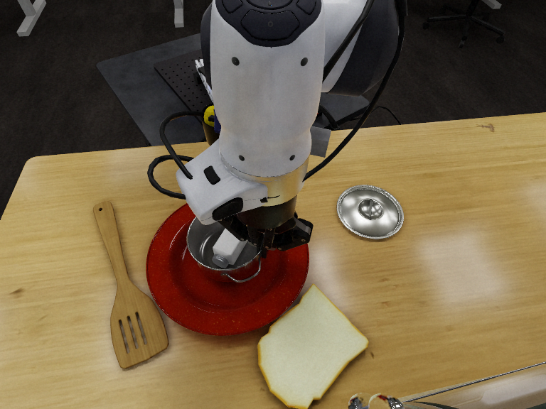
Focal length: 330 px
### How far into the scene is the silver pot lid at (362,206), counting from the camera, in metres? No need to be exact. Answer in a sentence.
The z-distance from the camera to the silver pot lid at (362,206) is 0.61 m.

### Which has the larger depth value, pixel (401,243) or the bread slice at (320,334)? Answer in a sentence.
Out of pixel (401,243) and the bread slice at (320,334), the one further from the camera is pixel (401,243).

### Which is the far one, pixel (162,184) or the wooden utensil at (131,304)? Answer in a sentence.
In terms of distance to the camera, between pixel (162,184) and the wooden utensil at (131,304) the larger belongs to pixel (162,184).

